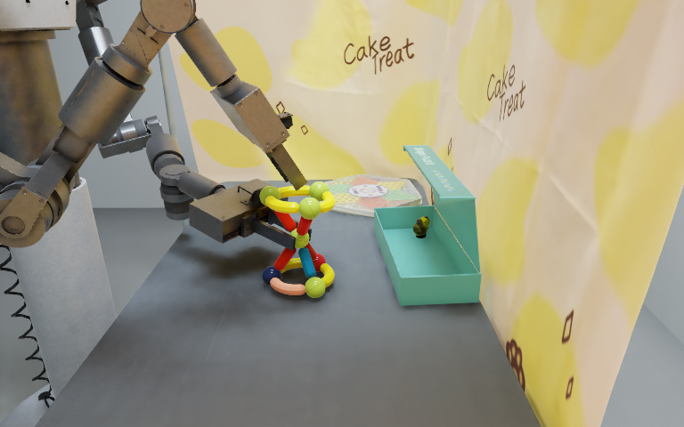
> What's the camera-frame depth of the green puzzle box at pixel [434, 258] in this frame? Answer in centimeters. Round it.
93 centimeters from the camera.
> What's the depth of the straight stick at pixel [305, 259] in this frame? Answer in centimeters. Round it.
81 centimeters from the camera.
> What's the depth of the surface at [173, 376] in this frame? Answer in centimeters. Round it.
64 centimeters from the camera.
